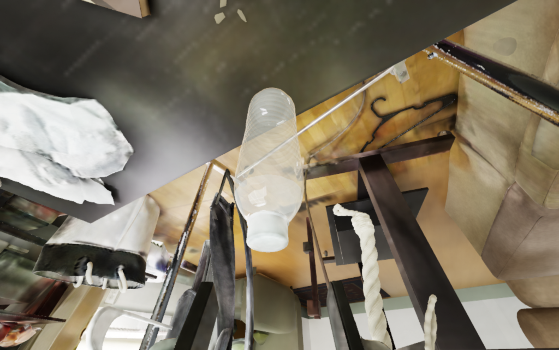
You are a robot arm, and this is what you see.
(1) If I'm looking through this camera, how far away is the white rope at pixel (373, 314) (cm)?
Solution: 13.7 cm or so.
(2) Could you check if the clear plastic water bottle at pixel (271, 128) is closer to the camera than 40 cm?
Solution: yes
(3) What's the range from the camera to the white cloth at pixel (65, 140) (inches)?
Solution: It's 11.0 in away.
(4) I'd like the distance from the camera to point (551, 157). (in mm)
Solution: Point (551, 157) sits about 413 mm away.
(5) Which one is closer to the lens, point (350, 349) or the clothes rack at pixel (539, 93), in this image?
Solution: Point (350, 349), by the look of it.
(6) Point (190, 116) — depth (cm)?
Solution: Its depth is about 28.2 cm.
